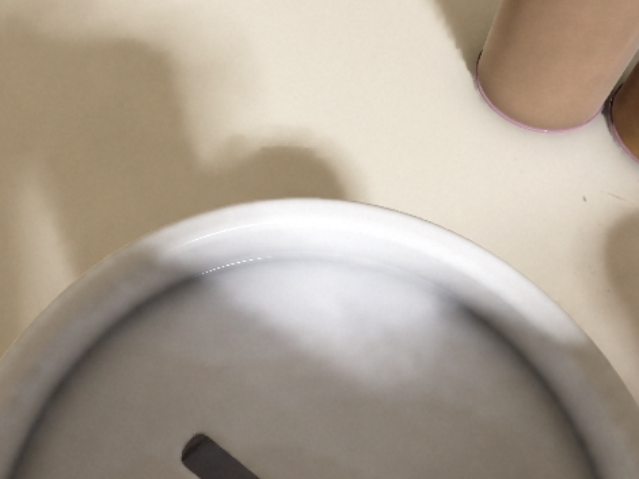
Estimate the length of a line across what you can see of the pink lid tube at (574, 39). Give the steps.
Actual span: about 6.6 cm
Edge pixels: (497, 10), (630, 60)
Span in the image = sqrt((630 - 497)^2 + (60 - 10)^2) = 142 px
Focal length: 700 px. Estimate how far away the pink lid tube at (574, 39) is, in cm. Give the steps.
Distance from the camera = focal length * actual span / span in the image = 700 * 6.6 / 142 = 32.5 cm
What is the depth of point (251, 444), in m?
0.08
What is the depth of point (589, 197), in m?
0.35
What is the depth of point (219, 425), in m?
0.08
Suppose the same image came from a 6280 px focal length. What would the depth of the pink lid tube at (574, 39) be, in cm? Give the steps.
Distance from the camera = focal length * actual span / span in the image = 6280 * 6.6 / 142 = 291.9 cm
